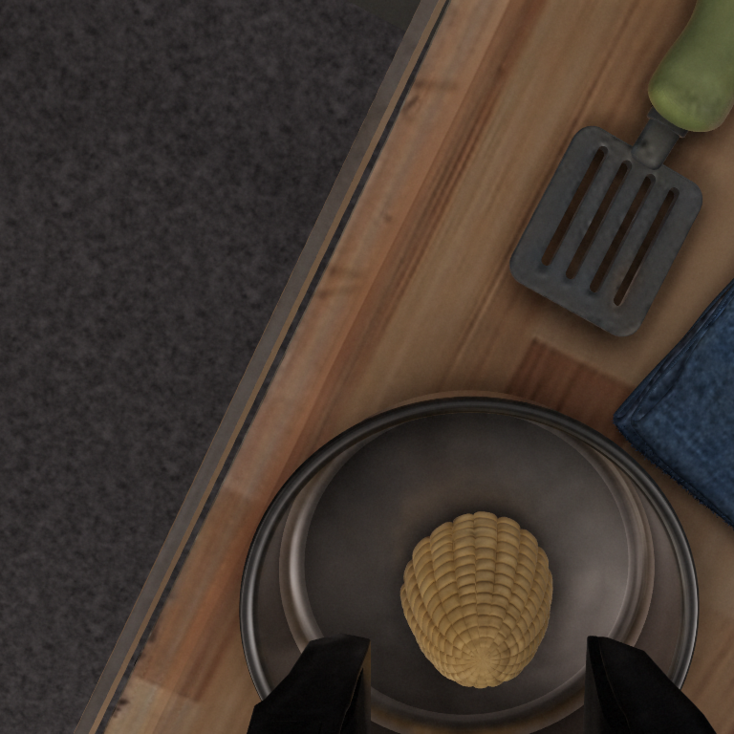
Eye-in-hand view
how much do i slide the jaws over and up or down so they're lined up on the slotted spatula
Use mm. right by 45 mm; up by 122 mm
Between the point at (703, 177) and the point at (669, 508), which lies closer to the gripper fingers? the point at (669, 508)
Estimate how much forward motion is left before the fingertips draw level with the slotted spatula. Use mm. 31 mm
